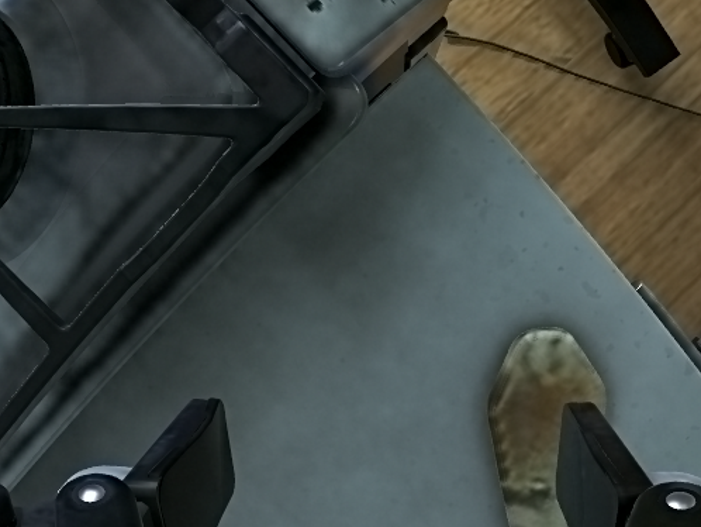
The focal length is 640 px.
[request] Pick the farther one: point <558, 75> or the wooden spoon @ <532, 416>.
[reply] point <558, 75>
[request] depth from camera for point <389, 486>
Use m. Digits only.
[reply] 0.271
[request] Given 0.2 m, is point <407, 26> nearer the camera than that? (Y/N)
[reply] N
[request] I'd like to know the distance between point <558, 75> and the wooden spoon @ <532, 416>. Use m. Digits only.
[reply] 0.969
